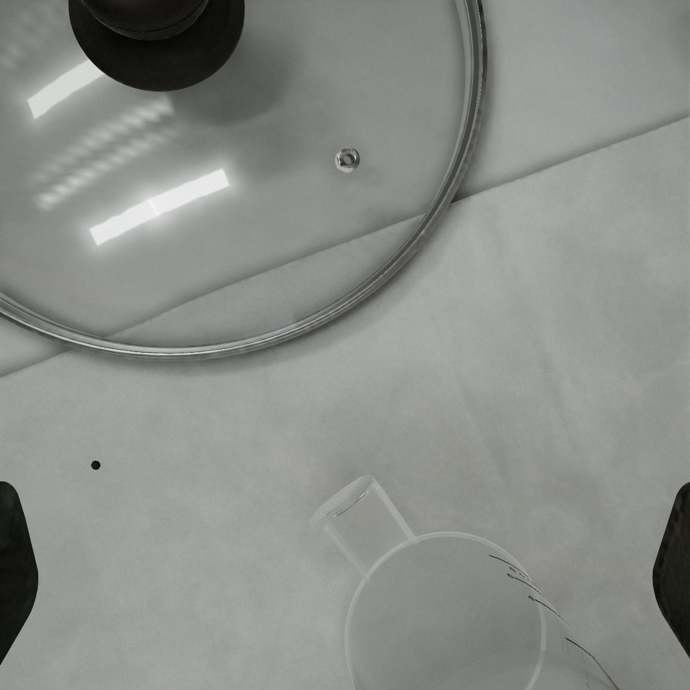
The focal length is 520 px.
Taken left-right from the claw, the point at x=556, y=267 is located 8.8 cm to the right.
The forward distance from the fingertips along the gripper's axis to the point at x=588, y=168 is 16.6 cm.
To line up on the point at x=588, y=168, the camera view shows the gripper should go up.
The left/right gap between the gripper fingers and the point at x=588, y=168 measures 10.4 cm to the right.
The Euclidean distance from the gripper fingertips to the point at x=589, y=386 is 16.8 cm.
